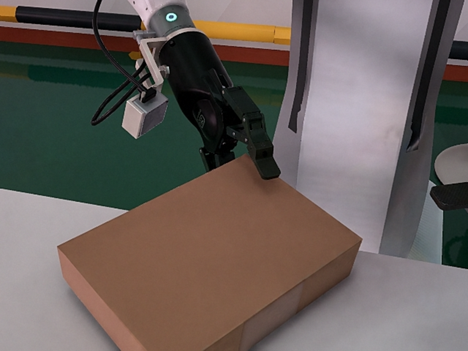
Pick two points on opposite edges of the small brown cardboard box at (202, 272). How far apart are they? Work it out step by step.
Real size ~ 25.1 cm
Endpoints: (100, 323), (326, 212)
Size in pixels = sqrt((326 - 100)**2 + (323 - 212)**2) = 252 px
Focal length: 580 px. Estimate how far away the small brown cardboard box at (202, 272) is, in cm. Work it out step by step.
Depth = focal length * real size / size in pixels = 580 * 25.1 / 252 = 57.8 cm
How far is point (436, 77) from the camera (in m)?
0.984
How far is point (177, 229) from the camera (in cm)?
57.6
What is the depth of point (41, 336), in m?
0.547
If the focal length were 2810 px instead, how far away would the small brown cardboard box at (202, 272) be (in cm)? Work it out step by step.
Depth = focal length * real size / size in pixels = 2810 * 25.1 / 252 = 279.9 cm
